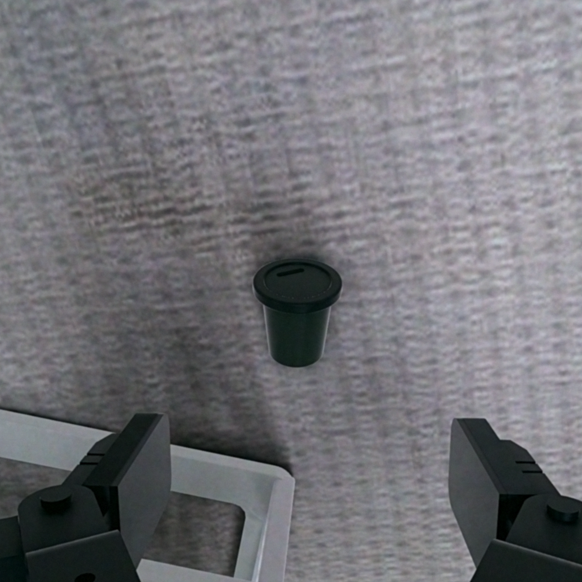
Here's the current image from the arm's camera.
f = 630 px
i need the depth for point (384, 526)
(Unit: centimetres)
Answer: 26.4 cm, roughly.
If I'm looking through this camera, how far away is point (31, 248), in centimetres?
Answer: The depth is 23.2 cm.
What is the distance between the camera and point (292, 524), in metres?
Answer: Somewhere near 0.268 m.
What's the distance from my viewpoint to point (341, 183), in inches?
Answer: Point (341, 183) sits about 8.4 in away.
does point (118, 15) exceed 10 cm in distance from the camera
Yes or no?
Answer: yes
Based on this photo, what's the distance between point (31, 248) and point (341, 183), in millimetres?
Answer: Best guess: 117 mm.
